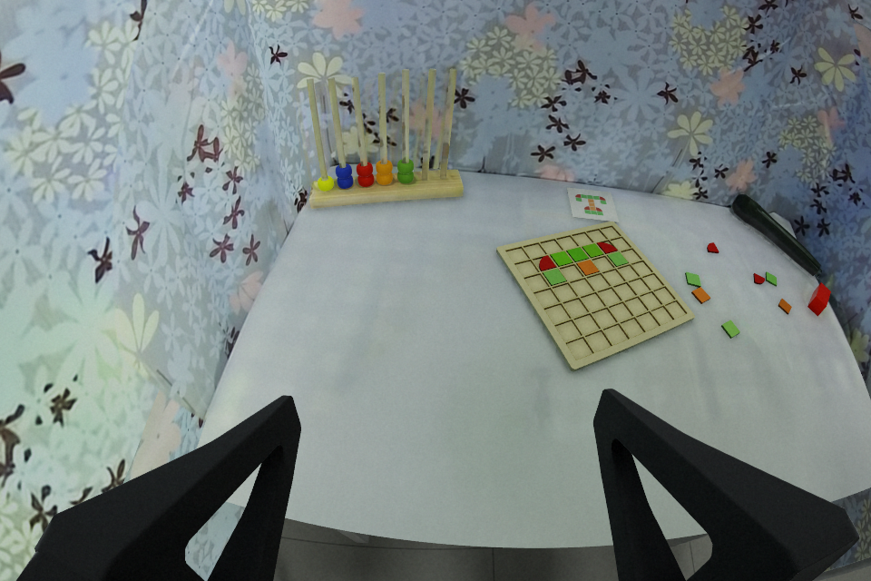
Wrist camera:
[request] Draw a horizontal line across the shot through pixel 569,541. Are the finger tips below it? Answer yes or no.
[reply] No.
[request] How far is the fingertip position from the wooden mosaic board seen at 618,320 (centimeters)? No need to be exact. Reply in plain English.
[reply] About 45 cm.
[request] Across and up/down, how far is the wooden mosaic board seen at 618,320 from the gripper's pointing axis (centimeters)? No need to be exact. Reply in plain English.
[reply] Go 23 cm right and 18 cm down.
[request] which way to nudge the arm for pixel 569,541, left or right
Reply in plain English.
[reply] From what I can see, right.
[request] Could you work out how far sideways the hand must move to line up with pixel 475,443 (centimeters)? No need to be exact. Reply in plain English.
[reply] Something like 3 cm right.
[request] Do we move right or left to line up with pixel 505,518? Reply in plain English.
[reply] Going by the photo, right.
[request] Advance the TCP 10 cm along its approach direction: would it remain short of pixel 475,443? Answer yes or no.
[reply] Yes
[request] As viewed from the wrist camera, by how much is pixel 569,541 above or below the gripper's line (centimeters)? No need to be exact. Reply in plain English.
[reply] About 28 cm down.
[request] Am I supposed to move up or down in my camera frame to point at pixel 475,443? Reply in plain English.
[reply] Move the hand down.
